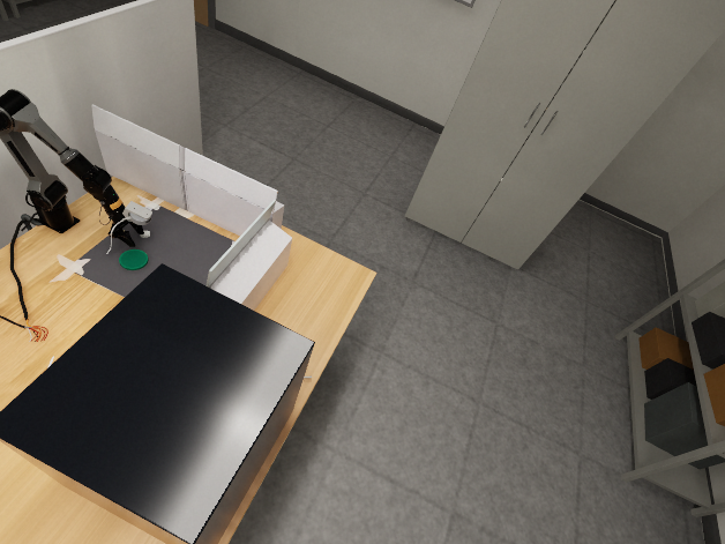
Input: How far does point <132, 459> lie from the point of view of this shot? Measure in meters. Number only.
Output: 0.7
Input: If I'm looking through this camera, how far away is the long white barrier near <117, 144>? Measure in meters. Number only.
Output: 1.5
Input: From this vantage point, how far off is point <149, 119>? Measure in meters. Number only.
Output: 2.2
Input: Looking at this photo, is point <179, 111> farther from the camera than the upright panel box near <241, 282>?
Output: yes
Input: Guess how far point <446, 287> is from the lens. Measure in meters. Number only.
Output: 2.7
Input: depth of point <477, 444>
Measure in meters. Number only.
Output: 2.1
Input: Say the depth of point <480, 439>. Measure in meters. Number only.
Output: 2.1
